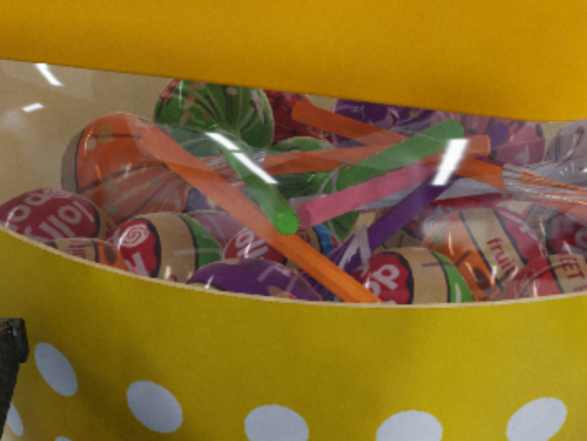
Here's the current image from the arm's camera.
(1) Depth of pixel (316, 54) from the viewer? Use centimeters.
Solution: 7.6 centimetres
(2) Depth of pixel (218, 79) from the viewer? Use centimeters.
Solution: 7.9 centimetres
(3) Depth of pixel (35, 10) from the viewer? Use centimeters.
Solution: 8.1 centimetres
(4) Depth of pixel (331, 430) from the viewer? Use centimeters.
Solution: 9.4 centimetres
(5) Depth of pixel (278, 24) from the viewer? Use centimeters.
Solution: 7.5 centimetres
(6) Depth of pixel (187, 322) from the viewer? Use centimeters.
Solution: 9.1 centimetres
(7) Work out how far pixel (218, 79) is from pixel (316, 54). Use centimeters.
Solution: 1.0 centimetres
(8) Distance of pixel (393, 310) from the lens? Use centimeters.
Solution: 8.6 centimetres
